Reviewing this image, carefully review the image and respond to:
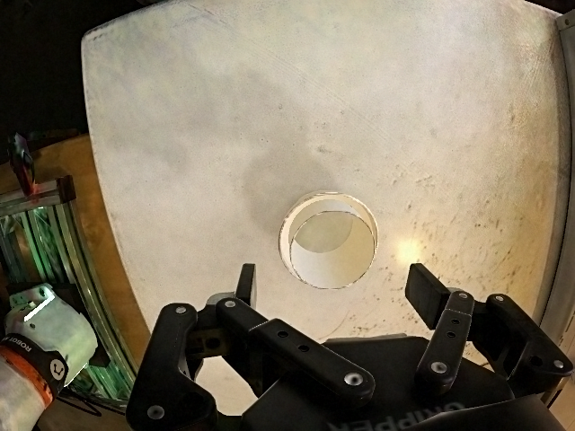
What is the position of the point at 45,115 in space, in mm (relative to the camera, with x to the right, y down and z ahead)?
(-1218, -504, 1054)

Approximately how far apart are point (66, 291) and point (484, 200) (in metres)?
0.589

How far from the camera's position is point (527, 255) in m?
0.266

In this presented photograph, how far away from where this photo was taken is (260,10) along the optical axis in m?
0.196

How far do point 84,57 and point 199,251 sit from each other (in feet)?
0.719

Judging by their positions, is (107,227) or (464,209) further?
(107,227)

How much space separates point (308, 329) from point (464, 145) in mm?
236

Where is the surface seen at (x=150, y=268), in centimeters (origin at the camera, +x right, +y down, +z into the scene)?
(-13.3, 5.2, 25.9)

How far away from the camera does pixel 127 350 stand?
18.36 inches

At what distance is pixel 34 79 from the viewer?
99.4 centimetres

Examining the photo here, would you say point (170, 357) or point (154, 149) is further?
point (154, 149)

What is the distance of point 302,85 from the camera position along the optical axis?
21.6cm

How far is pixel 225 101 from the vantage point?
8.59 inches

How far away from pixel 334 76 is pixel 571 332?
42.5 cm

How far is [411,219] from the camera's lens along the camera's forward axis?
252 mm

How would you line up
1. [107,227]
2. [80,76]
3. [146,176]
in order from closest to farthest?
[146,176]
[107,227]
[80,76]

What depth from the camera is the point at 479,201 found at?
247mm

